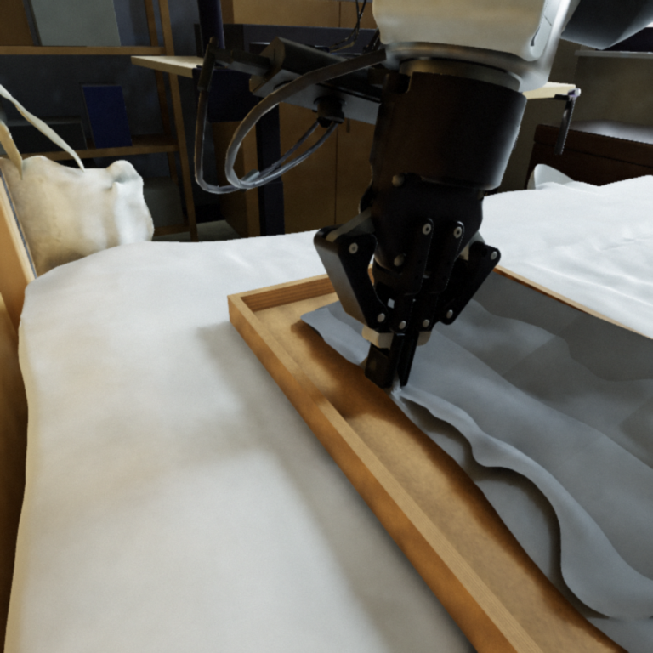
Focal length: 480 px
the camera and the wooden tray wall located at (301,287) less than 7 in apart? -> no
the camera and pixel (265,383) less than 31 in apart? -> yes
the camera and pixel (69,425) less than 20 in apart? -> yes
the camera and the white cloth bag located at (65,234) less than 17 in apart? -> no
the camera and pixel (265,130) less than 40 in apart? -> no
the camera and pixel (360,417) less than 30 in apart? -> yes
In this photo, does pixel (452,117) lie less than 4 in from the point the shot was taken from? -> no
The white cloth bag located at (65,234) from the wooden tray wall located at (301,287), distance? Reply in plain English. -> They're about 12.1 in apart.
